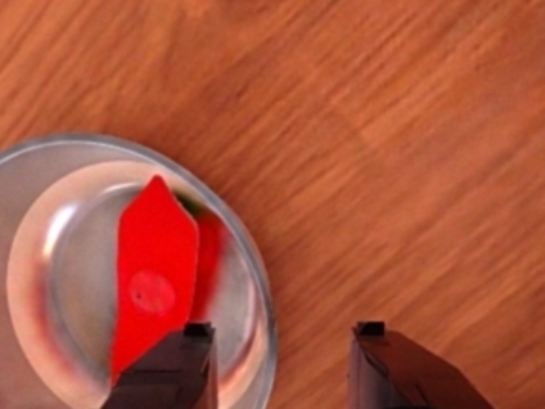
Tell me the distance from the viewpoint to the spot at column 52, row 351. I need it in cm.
20.2
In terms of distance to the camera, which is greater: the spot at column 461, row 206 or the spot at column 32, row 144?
spot at column 461, row 206
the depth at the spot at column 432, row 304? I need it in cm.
18.1
